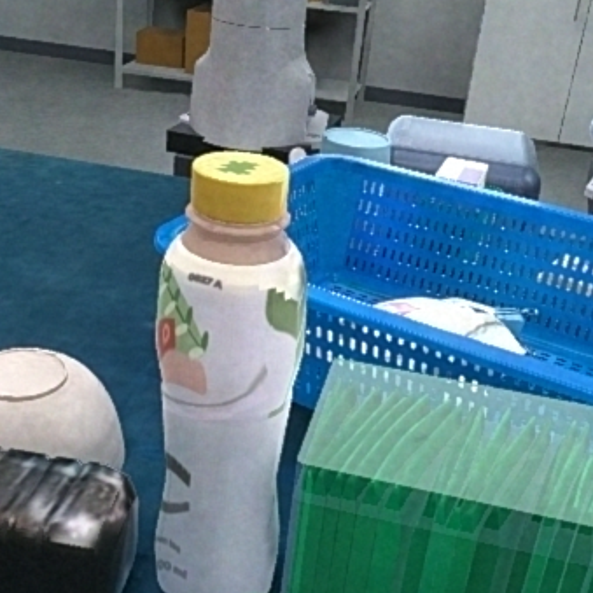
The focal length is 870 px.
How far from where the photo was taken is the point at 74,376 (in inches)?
19.31

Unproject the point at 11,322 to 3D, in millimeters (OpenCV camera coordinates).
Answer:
(-213, 19, 645)

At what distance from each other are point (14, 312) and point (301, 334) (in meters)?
0.363

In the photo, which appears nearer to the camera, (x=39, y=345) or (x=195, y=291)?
(x=195, y=291)

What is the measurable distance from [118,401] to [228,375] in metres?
0.236

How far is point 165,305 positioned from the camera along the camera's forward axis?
357mm

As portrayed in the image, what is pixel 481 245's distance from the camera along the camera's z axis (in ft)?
2.306

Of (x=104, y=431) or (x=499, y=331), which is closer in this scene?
(x=104, y=431)

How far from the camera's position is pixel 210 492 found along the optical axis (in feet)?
1.266

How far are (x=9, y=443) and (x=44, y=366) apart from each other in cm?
5.6

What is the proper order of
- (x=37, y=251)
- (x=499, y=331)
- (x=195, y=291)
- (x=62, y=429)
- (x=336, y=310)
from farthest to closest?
(x=37, y=251) → (x=499, y=331) → (x=336, y=310) → (x=62, y=429) → (x=195, y=291)

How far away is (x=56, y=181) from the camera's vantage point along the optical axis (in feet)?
3.031

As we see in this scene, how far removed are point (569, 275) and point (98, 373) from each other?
0.361 meters

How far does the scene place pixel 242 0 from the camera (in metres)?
0.963

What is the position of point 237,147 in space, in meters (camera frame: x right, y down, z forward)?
(-0.070, -0.175, 1.020)

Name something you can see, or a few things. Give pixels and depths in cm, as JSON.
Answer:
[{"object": "white bottle", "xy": [231, 340], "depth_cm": 34.6}]

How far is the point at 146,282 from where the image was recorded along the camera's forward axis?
2.389 feet

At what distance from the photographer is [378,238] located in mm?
741
